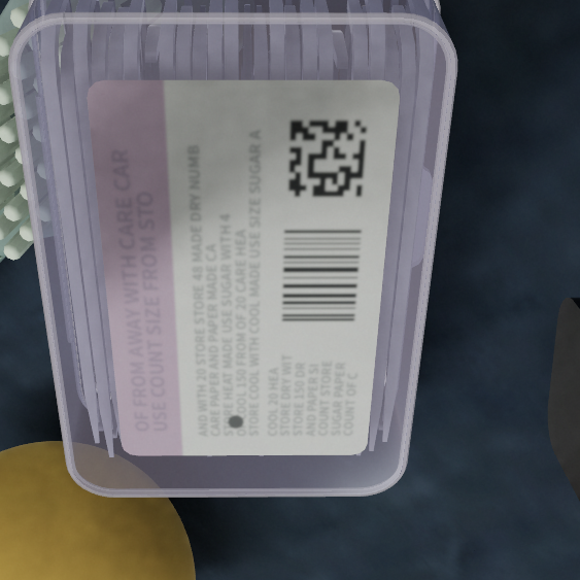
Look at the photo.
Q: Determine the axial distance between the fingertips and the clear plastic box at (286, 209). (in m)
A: 0.011 metres
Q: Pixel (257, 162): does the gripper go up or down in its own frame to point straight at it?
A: up
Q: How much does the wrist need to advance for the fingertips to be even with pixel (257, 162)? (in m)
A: 0.009 metres
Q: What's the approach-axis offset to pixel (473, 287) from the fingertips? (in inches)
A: 1.6 inches
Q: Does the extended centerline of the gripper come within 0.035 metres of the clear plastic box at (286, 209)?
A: yes
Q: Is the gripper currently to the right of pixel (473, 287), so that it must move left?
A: no
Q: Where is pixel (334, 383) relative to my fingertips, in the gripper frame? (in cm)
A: right by 1.2 centimetres, then down by 1.5 centimetres, then forward by 1.9 centimetres
